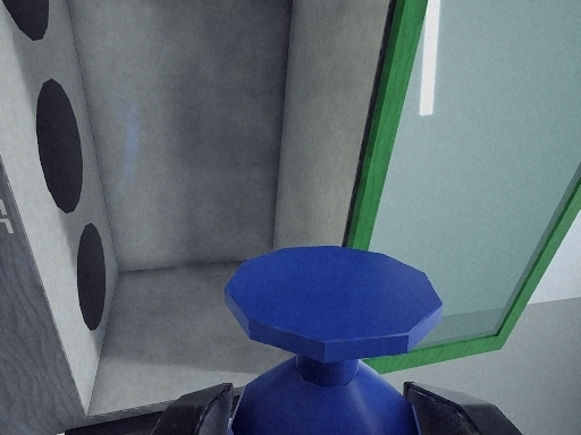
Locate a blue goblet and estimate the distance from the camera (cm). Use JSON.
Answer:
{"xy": [354, 289], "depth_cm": 6.9}

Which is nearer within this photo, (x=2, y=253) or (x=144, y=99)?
(x=2, y=253)

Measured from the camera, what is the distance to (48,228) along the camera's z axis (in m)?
0.16

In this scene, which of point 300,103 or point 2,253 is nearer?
point 2,253

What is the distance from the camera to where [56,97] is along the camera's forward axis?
0.18 meters

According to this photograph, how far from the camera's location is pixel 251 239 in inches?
13.19

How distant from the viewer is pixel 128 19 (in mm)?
224

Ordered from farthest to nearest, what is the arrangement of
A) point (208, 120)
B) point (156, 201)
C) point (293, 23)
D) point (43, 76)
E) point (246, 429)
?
point (156, 201)
point (208, 120)
point (293, 23)
point (43, 76)
point (246, 429)

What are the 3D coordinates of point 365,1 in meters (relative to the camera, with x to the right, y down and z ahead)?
(0.033, -0.094, 0.151)

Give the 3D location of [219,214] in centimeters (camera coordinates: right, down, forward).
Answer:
(-6.4, -0.3, 31.2)

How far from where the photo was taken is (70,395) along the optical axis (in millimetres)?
188

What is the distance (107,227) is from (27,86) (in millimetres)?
149

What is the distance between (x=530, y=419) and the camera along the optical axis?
136.2 centimetres

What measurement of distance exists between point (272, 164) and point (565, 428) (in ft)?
6.17

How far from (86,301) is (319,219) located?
0.15m

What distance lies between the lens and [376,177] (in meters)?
0.16

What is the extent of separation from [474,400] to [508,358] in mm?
1447

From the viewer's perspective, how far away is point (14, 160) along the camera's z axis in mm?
134
